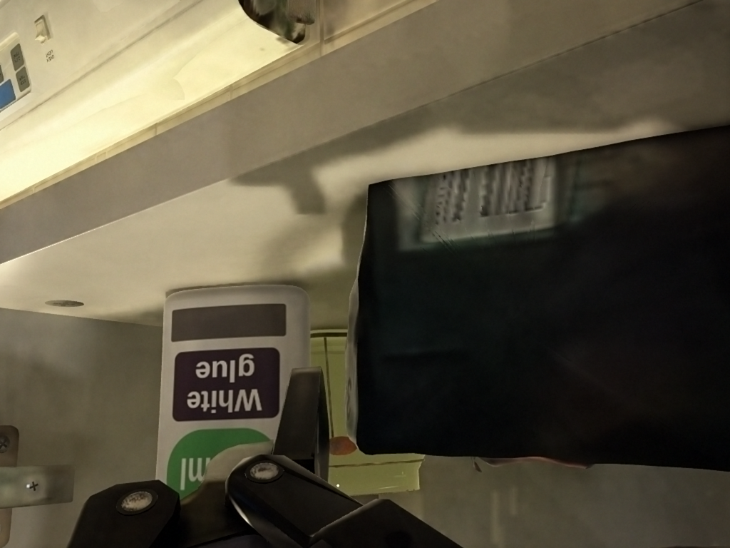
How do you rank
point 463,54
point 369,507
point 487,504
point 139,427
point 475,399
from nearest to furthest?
point 369,507, point 463,54, point 475,399, point 139,427, point 487,504

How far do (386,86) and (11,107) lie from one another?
649 millimetres

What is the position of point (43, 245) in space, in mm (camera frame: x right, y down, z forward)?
(-96, -8, 216)

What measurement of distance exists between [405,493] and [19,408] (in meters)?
0.24

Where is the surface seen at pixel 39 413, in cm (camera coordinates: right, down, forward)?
(-13.7, 5.9, 30.7)

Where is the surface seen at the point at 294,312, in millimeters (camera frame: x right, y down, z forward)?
(-26, 14, 268)

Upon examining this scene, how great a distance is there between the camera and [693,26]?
0.359ft

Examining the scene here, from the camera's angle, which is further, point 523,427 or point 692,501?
point 692,501

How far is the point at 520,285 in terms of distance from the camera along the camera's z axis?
0.15 metres

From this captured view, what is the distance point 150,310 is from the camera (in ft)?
1.05

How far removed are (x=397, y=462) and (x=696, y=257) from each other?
0.26m

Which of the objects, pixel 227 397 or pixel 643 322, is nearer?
pixel 643 322

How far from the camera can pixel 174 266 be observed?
243 mm

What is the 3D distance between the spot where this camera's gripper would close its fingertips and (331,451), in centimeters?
20.0

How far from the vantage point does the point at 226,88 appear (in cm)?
65.0

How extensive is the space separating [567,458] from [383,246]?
2.37 inches

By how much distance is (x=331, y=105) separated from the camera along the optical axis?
14.7 cm

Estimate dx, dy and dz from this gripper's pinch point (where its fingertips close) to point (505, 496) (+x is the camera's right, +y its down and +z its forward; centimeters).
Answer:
(4.5, 10.1, 23.8)

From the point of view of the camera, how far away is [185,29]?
1.713 feet

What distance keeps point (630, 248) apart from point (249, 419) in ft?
0.51

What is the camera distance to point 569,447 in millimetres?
143

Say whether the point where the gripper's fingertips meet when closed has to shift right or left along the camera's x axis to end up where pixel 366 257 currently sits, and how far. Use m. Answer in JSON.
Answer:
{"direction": "left", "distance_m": 0.033}

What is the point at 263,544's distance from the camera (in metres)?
0.11

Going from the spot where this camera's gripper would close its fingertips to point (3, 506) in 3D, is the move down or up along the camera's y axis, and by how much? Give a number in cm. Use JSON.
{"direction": "down", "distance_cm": 6.4}

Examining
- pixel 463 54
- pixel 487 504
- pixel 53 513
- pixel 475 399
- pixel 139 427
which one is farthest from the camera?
pixel 487 504

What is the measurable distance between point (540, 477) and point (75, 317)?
10.01 inches

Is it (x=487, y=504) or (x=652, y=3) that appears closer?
(x=652, y=3)
